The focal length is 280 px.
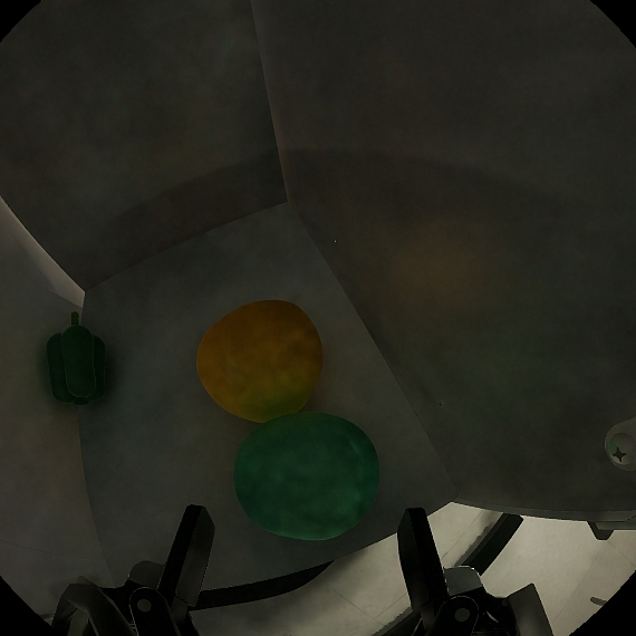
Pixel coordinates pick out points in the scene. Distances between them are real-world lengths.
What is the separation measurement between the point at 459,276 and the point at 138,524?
22.0 cm

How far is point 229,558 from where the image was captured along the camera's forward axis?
0.117 metres

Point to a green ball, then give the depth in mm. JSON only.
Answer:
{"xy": [273, 475], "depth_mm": 89}

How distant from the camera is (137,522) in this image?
4.91 inches

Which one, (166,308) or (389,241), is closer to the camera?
(389,241)

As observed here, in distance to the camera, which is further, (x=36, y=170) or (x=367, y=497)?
(x=36, y=170)

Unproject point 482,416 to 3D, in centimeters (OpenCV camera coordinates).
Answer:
(6.0, 3.6, 8.8)

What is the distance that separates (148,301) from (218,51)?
0.204 meters

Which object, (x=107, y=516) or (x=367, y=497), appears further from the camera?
(x=107, y=516)

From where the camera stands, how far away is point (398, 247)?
10.4cm

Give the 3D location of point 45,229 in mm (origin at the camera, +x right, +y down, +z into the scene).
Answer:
(-237, -75, 157)

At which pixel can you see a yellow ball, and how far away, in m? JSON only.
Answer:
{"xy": [250, 350], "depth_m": 0.117}

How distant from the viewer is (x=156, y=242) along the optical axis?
0.233 meters

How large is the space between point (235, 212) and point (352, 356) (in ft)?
0.568

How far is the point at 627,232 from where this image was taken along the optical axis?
24mm

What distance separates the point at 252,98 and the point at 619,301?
23.5 centimetres

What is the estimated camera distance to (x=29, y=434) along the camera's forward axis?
0.342 ft

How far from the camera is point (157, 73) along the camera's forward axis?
11.9 cm

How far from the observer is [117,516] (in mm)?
126

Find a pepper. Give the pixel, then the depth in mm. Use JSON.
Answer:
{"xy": [79, 369], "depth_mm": 145}
